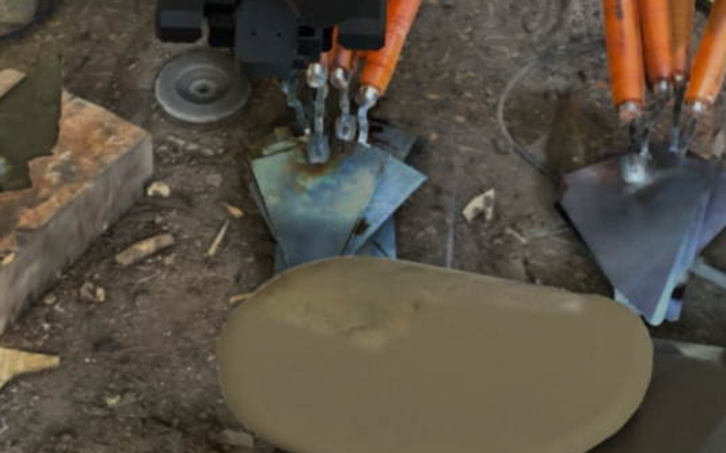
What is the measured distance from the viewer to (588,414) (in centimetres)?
96.6

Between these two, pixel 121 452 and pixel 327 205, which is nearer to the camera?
pixel 121 452

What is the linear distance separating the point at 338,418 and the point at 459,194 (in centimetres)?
37.3

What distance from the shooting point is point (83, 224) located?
1.21 m

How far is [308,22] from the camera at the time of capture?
0.98 m

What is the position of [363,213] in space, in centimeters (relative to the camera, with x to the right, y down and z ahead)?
(-0.1, -1.2, 121.3)

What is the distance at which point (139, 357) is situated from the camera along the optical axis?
1.15 m

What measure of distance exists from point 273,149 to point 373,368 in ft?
1.10

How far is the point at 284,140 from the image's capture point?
128.8 cm

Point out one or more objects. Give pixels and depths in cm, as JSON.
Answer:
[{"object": "trowel", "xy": [316, 202], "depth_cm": 122.0}]

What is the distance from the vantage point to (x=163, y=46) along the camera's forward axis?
140.2 cm

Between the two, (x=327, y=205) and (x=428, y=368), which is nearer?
(x=428, y=368)

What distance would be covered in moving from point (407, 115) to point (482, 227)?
0.527ft

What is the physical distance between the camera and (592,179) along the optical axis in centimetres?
128.4

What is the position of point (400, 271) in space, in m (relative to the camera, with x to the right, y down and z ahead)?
(0.028, 0.034, 1.040)

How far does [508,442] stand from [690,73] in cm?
51.7

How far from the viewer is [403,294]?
1.03 metres
